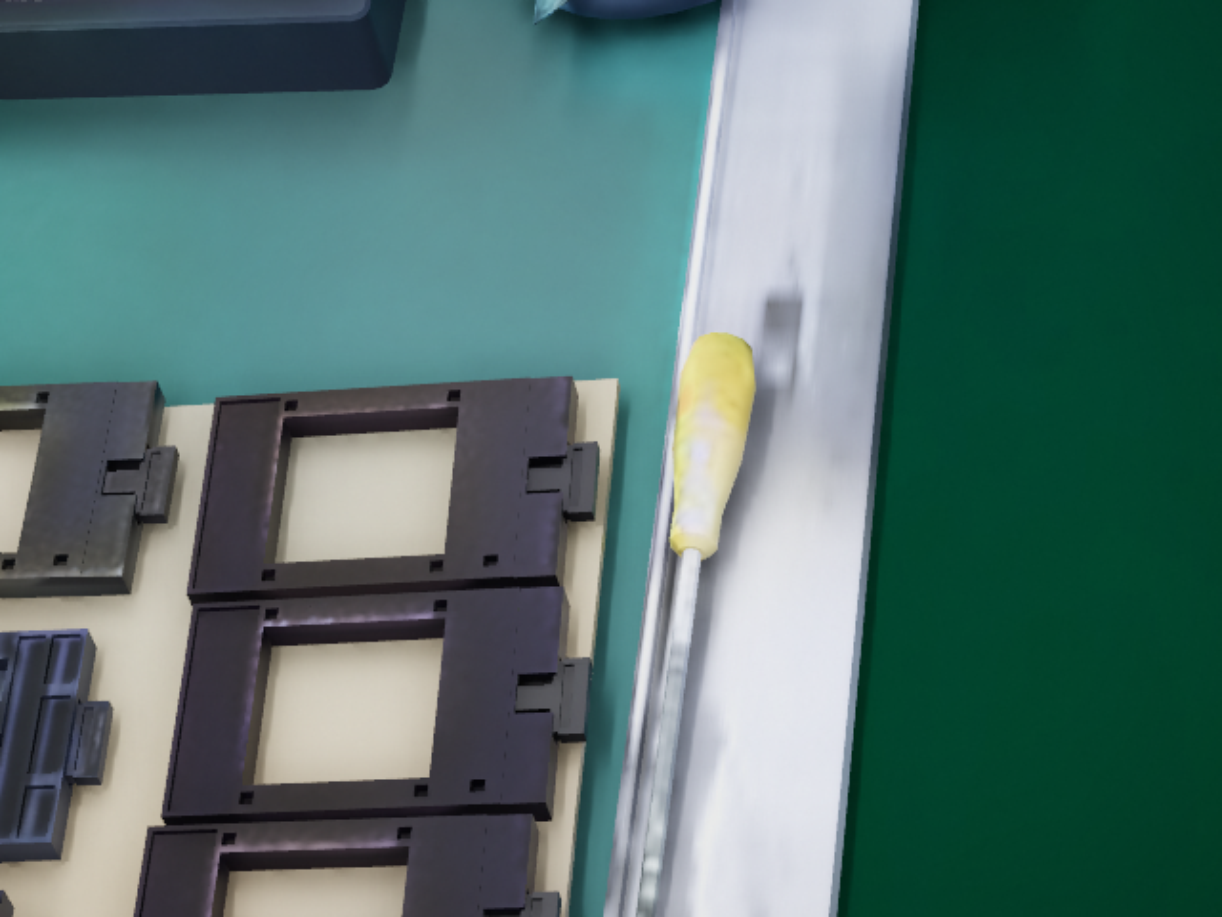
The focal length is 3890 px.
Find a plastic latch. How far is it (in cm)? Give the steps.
Location: (98, 734)
Opposite edges: (82, 785), (96, 701)
Size in the image = √((96 − 82)² + (785 − 701)²) = 85 px
Real size ≈ 1.9 cm
Depth = focal length × real size / size in the image = 3890 × 1.9 / 85 = 87.0 cm
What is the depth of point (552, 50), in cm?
91.8
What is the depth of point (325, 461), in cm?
84.9
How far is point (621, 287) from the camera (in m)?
0.87
